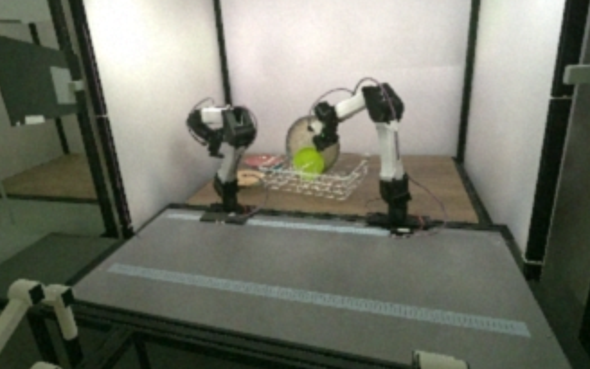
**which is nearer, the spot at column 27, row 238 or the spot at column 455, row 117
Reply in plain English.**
For the spot at column 27, row 238 versus the spot at column 455, row 117, closer to the camera is the spot at column 27, row 238.

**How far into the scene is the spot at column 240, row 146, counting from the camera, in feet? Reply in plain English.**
The spot at column 240, row 146 appears at a camera distance of 4.1 ft.

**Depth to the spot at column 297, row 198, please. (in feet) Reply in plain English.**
The camera sees the spot at column 297, row 198 at a depth of 5.0 ft.

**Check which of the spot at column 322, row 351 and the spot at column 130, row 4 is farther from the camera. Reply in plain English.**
Seen from the camera, of the spot at column 322, row 351 and the spot at column 130, row 4 the further one is the spot at column 130, row 4.

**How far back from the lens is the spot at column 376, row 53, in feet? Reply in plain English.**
Relative to the camera, the spot at column 376, row 53 sits at a depth of 6.1 ft.

